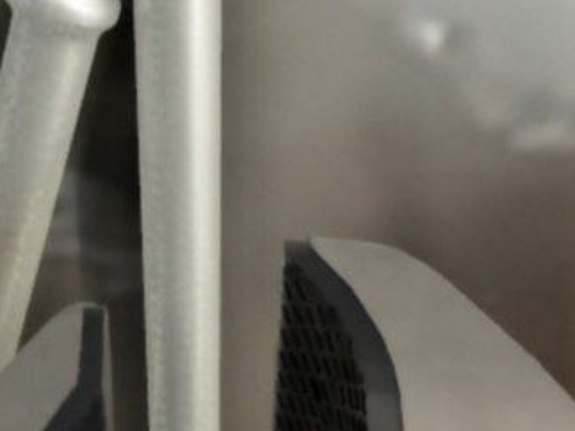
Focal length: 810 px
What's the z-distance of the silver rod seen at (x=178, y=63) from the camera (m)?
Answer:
0.099 meters
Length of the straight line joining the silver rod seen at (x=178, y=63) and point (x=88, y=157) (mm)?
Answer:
27 millimeters
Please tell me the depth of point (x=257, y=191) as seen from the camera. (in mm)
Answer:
122 millimeters
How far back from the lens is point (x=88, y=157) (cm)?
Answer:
11.8 centimeters
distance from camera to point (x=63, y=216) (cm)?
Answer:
12.2 centimeters
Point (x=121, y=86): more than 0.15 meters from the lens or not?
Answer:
No
